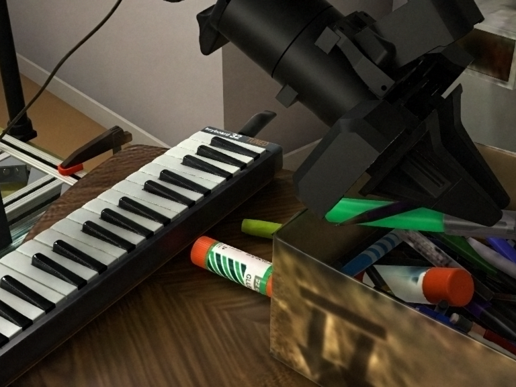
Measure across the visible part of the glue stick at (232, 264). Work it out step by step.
Actual span: about 2.5 cm
Endpoints: (227, 278), (239, 250)
Span in pixels = sqrt((239 - 227)^2 + (278 - 250)^2) = 30 px
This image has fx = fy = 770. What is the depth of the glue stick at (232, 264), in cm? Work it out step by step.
Distance from the camera = focal length * actual span / span in pixels = 770 * 2.5 / 30 = 64.2 cm
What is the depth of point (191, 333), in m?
0.59
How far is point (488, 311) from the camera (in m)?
0.52
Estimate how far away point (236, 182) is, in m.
0.70
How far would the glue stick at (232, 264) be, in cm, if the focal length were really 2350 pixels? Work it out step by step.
Distance from the camera = focal length * actual span / span in pixels = 2350 * 2.5 / 30 = 195.8 cm
